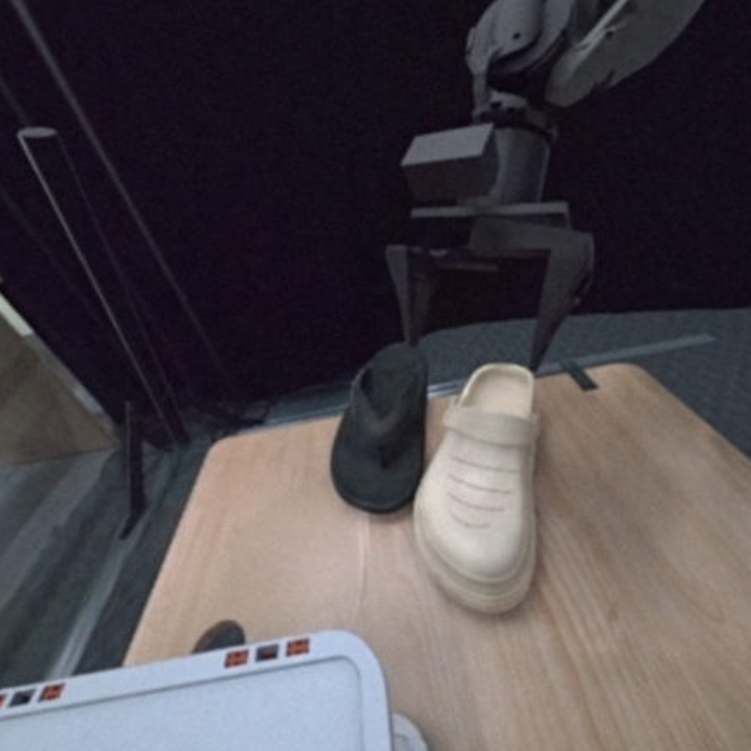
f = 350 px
- In the actual world, the black flip flop at 394,411 is how far from the cream clog at 473,523, in mm? Answer in a sentence.
- The black flip flop at 394,411 and the cream clog at 473,523 are 147 millimetres apart.
- Depth check: which is nearer the camera, the black flip flop or the cream clog? Answer in a sentence.
- The black flip flop and the cream clog differ in depth, and the closer of them is the cream clog.
- Planning a pinch grasp: is the black flip flop narrower than the 75 millimetres finger gap? Yes or no?
- no
- The cream clog — how wide is it in reality, in mm? Answer in a sentence.
- The cream clog measures 101 millimetres across.
- Guess the length of the cream clog. I need it in mm. Answer in a sentence.
- Physically, the cream clog is about 255 millimetres in length.
